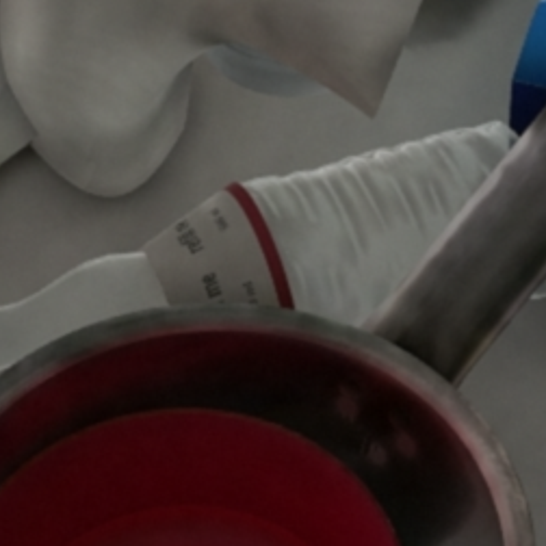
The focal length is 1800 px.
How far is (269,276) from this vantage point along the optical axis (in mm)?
522

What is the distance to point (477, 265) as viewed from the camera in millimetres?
491

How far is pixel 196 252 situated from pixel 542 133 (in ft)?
0.349

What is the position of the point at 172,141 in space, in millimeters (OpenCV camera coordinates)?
(-35, -46, 630)

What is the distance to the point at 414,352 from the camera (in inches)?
19.01

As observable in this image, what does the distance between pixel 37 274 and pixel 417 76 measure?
0.159m

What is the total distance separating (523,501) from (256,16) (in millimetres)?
155

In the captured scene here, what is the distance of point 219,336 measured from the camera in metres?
0.488

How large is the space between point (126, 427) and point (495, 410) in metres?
0.124

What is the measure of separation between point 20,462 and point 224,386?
2.36 inches

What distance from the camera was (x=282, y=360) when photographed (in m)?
0.494

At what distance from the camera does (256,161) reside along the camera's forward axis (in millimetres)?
627

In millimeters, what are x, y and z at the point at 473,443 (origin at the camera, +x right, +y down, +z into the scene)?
(51, 44, 460)

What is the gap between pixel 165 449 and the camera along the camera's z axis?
20.19 inches

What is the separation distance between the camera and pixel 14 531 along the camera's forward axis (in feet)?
1.635

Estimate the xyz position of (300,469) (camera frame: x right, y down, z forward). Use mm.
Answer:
(8, 55, 505)

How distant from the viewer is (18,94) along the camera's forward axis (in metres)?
0.631
